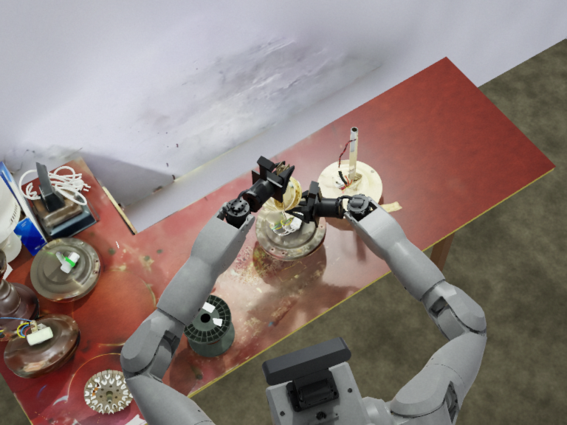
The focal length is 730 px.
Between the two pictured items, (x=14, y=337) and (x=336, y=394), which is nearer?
(x=336, y=394)

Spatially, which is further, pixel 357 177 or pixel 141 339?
pixel 357 177

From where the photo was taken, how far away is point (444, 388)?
1.603 m

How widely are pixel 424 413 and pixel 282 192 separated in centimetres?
70.7

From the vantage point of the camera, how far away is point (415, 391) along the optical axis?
1603 millimetres

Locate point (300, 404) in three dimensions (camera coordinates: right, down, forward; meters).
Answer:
(0.035, 0.385, 1.469)

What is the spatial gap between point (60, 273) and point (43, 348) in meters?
0.264

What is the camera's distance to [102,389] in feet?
6.804

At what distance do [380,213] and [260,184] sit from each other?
36.2 centimetres

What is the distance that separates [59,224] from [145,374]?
2.675 feet

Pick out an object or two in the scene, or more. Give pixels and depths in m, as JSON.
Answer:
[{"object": "grey fan motor", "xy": [65, 276], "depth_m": 2.263}, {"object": "brown fan motor", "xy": [62, 334], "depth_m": 2.133}, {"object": "grey round metal rotor", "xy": [104, 384], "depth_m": 2.056}]

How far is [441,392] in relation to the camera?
1.585 meters

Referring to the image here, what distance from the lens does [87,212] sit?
2.409 meters

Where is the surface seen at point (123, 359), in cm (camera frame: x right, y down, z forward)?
(-39.0, 36.0, 179.3)

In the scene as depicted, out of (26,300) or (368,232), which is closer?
(368,232)

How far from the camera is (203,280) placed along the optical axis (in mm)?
1845

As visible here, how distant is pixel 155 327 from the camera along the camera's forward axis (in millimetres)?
1799

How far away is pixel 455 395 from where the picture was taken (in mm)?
1653
